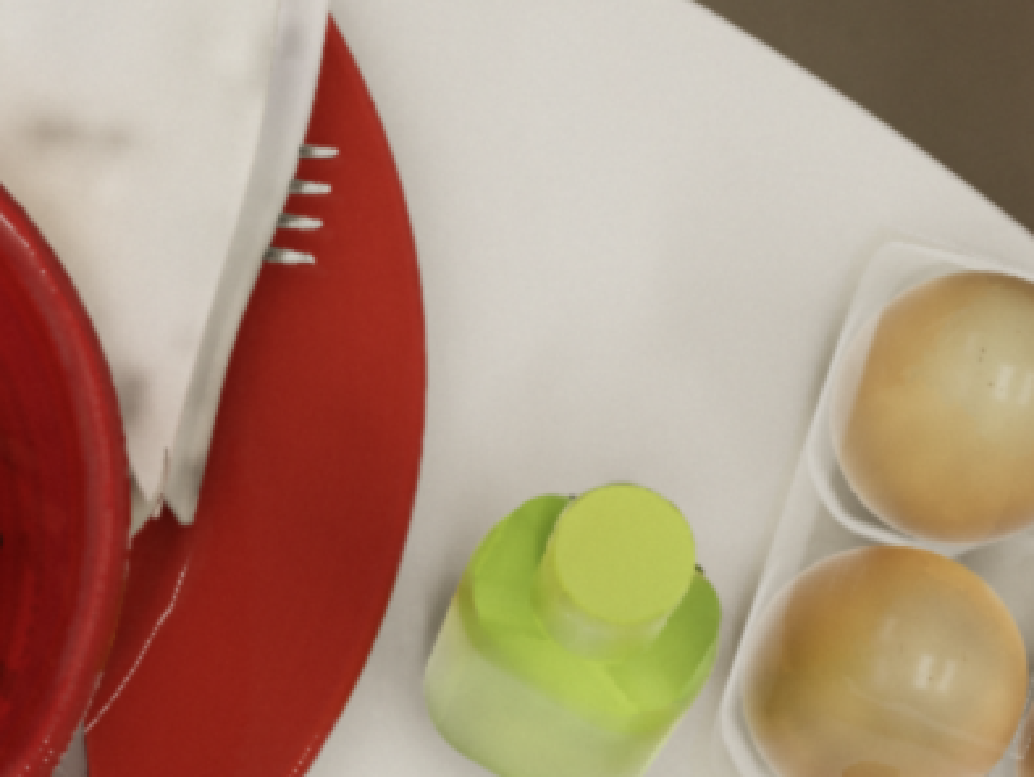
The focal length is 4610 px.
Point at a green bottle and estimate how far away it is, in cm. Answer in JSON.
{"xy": [581, 594], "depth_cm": 67.1}
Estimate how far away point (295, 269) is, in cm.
78.7
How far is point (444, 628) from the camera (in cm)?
74.1
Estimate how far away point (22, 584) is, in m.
0.75
